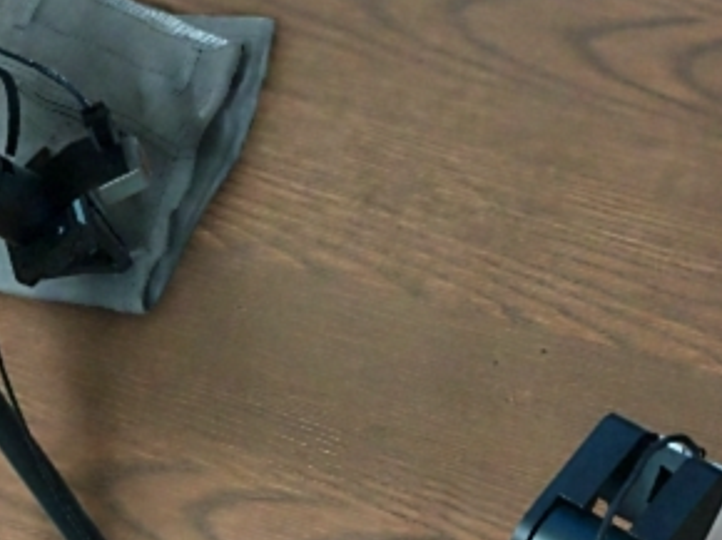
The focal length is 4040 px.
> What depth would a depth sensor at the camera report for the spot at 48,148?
~315 centimeters
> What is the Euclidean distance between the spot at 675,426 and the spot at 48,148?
~54 centimeters
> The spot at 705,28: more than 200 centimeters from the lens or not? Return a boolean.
true
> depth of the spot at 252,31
~329 centimeters
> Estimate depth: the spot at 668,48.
~317 centimeters
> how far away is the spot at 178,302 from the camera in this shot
~319 centimeters
